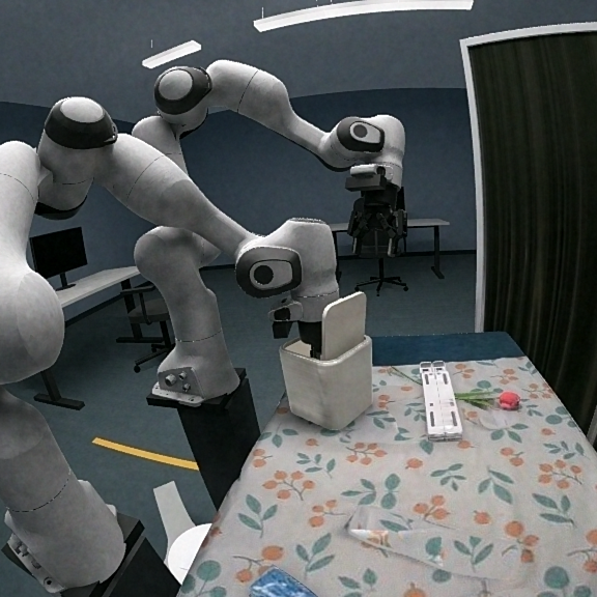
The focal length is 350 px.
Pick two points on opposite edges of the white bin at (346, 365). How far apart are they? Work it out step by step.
True span ~ 17.1 cm
Edges: (282, 370), (372, 357)
Span in the image = sqrt((372 - 282)**2 + (370 - 357)**2) = 91 px
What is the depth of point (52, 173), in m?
0.370
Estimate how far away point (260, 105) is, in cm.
64.3
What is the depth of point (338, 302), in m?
0.577
